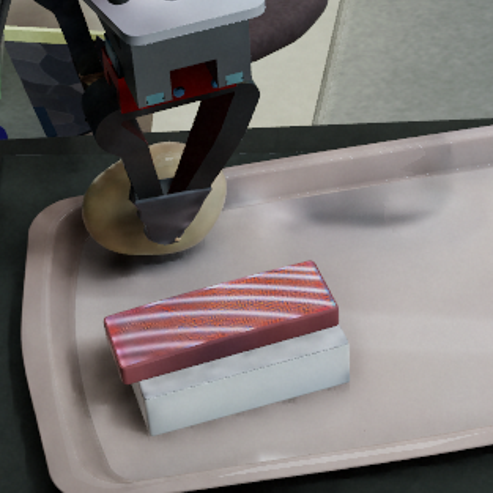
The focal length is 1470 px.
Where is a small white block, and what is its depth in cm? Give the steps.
Position in the image: (251, 381)
Edges: (142, 410), (349, 351)
Size in pixels = sqrt((349 - 142)^2 + (410 - 351)^2) = 215 px
True size ≈ 7.2 cm
Depth = focal length * true size / size in pixels = 1470 * 7.2 / 215 = 49.2 cm
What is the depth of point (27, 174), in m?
0.610
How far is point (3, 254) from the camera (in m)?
0.575
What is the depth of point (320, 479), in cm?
47.5
